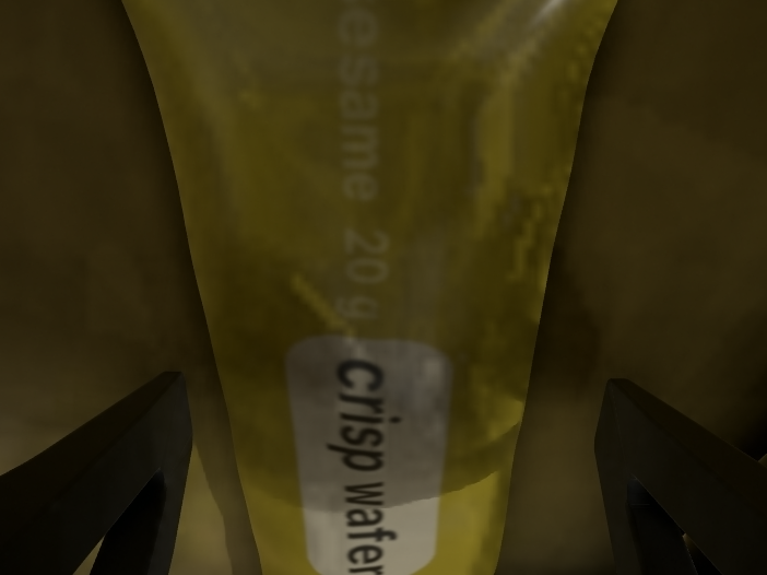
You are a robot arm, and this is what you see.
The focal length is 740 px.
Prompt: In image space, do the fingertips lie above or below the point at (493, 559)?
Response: above

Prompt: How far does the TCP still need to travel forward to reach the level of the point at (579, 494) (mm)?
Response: 11 millimeters

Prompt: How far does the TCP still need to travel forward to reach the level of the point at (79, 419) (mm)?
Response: 7 millimeters

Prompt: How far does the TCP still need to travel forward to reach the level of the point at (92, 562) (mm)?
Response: 15 millimeters

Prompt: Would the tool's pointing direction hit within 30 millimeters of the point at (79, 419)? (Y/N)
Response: N

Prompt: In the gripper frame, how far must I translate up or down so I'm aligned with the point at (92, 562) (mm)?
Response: 56 millimeters down

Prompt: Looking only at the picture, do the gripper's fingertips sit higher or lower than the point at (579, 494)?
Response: higher

